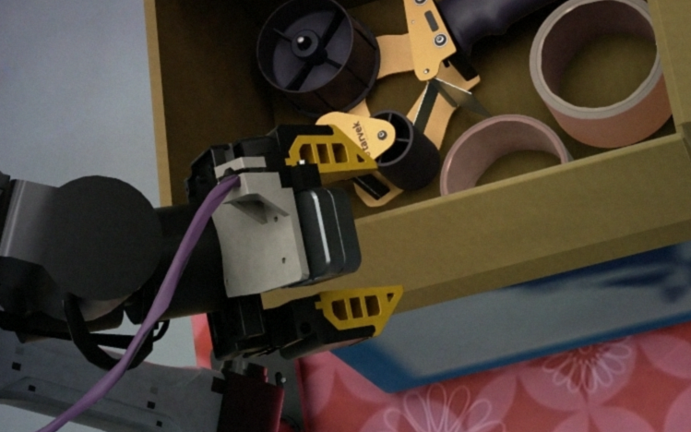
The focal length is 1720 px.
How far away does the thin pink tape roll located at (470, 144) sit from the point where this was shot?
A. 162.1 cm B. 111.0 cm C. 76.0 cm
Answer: B.
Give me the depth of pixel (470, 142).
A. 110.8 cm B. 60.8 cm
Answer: A.
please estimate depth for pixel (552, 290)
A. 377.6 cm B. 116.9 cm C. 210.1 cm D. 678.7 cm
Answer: B.
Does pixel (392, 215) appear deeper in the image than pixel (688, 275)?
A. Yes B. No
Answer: B.
